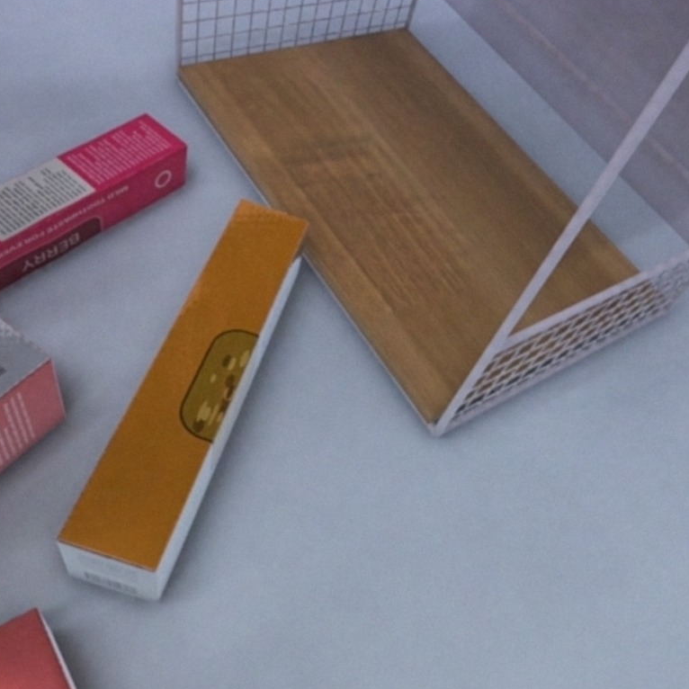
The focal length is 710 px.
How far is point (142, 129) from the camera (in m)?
0.397
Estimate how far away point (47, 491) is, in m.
0.304
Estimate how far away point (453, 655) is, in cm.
30.5
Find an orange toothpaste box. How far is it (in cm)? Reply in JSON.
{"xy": [248, 265], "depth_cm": 34.3}
